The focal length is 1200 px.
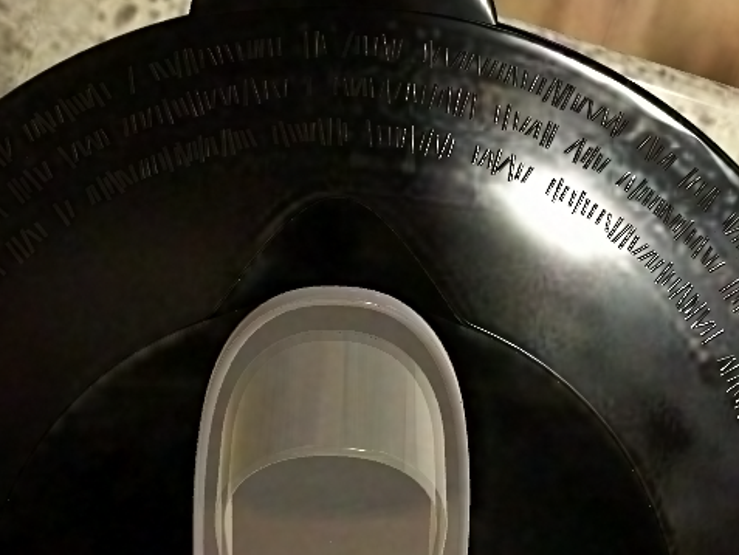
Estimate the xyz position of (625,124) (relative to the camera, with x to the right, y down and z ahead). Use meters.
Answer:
(0.032, -0.019, 0.150)

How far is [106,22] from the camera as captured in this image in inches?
15.51

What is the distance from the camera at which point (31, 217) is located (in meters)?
0.151

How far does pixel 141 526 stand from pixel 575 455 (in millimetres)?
67

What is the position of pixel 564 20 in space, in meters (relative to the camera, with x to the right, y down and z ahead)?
(0.208, -0.273, 1.295)

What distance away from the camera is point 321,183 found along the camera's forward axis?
0.149 meters

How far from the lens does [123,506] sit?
0.178 meters

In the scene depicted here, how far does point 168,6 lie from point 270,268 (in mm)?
265

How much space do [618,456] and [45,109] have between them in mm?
85

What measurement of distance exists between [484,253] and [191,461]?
0.061m

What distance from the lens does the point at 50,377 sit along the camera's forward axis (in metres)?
0.151

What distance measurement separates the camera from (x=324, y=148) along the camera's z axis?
0.488ft

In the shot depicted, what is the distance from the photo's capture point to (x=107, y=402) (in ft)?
0.515

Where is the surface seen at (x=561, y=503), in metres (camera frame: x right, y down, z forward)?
(0.028, 0.032, 0.174)

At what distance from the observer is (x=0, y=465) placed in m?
0.153

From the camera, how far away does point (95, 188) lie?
0.493 ft
